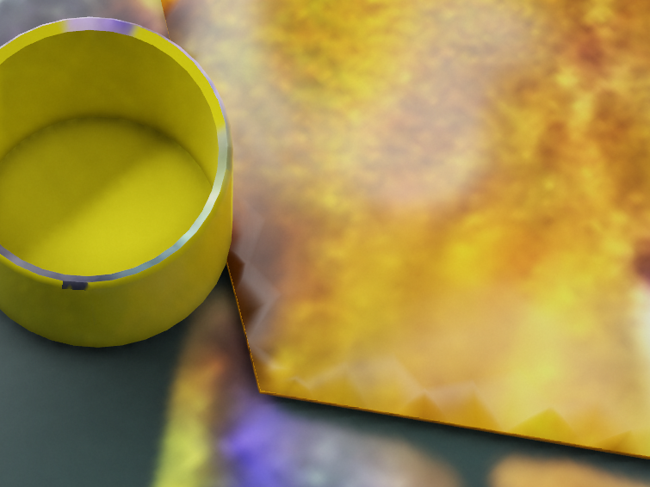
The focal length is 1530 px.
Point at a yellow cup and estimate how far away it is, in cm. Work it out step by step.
Pixel: (69, 216)
Endpoints: (88, 17), (88, 346)
Size in the image = 346 − 17 = 329 px
Physical size ≈ 9.4 cm
Distance = focal length × physical size ÷ size in the image = 1530 × 9.4 ÷ 329 = 43.7 cm
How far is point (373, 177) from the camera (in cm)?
46.5
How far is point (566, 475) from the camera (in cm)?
44.8
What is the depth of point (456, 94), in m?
0.474
